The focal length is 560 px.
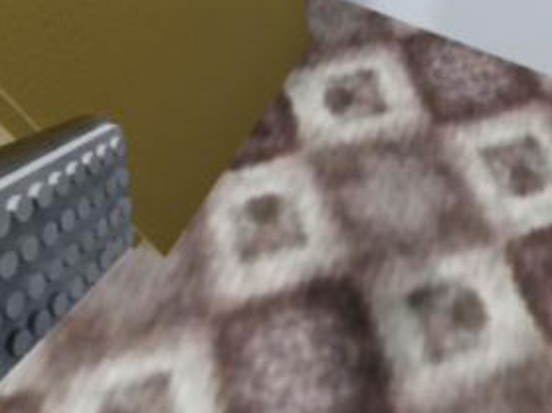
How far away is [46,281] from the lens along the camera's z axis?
0.266 feet

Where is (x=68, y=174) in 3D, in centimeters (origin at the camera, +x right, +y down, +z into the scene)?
(-2.7, -0.5, 8.3)

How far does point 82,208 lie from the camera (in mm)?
86

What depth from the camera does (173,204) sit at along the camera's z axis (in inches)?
31.30

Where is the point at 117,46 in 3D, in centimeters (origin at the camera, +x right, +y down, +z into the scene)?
(-14.8, -15.8, 57.4)

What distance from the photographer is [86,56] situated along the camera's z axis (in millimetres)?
546

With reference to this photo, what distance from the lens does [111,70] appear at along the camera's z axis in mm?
582

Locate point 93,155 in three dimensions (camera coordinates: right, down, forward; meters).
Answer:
(-0.025, -0.008, 0.087)

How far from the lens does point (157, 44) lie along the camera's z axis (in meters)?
0.62

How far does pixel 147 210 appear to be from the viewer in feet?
2.45

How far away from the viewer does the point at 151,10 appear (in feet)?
1.94

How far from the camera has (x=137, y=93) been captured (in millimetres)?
631
